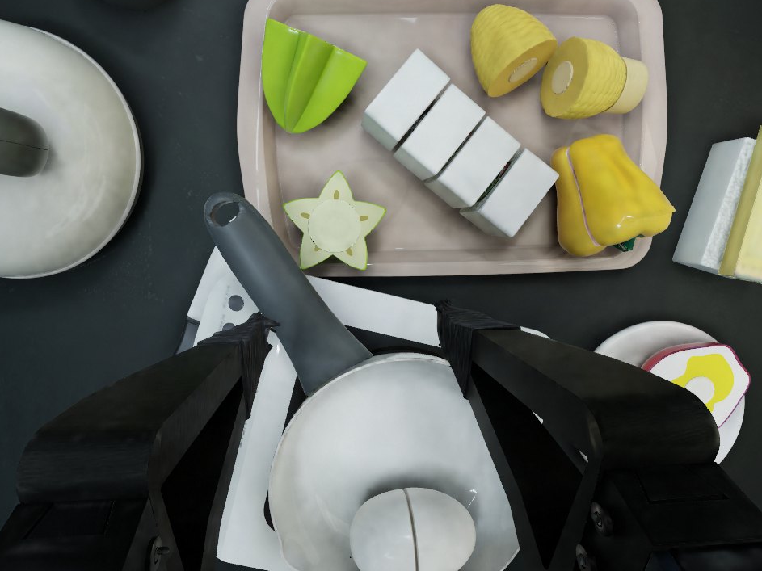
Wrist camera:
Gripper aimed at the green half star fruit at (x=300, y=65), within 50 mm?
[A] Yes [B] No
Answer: [B] No
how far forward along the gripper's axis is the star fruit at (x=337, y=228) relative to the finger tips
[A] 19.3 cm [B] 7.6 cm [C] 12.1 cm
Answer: [B] 7.6 cm
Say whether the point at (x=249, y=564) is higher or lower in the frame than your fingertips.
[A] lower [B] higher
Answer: [A] lower
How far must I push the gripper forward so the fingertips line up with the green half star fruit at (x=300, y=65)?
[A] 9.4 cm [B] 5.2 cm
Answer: [A] 9.4 cm
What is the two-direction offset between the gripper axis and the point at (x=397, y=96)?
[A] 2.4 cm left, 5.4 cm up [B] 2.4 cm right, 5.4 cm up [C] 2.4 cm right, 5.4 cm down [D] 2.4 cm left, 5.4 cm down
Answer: [B] 2.4 cm right, 5.4 cm up
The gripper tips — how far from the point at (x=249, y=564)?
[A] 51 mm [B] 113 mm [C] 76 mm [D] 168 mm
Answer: [D] 168 mm
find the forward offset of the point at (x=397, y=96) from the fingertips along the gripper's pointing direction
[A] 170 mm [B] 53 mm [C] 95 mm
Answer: [C] 95 mm
